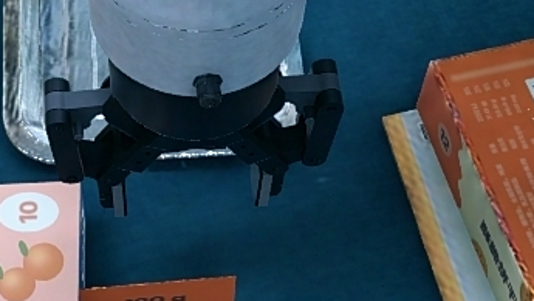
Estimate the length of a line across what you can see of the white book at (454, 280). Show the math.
Real size ≈ 2.9 cm
Edge pixels: (438, 287), (482, 269)
Size in pixels = sqrt((482 - 438)^2 + (287 - 269)^2) = 48 px
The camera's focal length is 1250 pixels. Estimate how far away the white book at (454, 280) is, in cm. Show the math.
Depth = focal length * real size / size in pixels = 1250 * 2.9 / 48 = 75.5 cm
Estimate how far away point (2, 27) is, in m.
0.81
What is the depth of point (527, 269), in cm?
66.6
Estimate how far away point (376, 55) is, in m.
0.80
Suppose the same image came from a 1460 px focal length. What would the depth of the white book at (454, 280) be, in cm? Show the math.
Depth = focal length * real size / size in pixels = 1460 * 2.9 / 48 = 88.2 cm
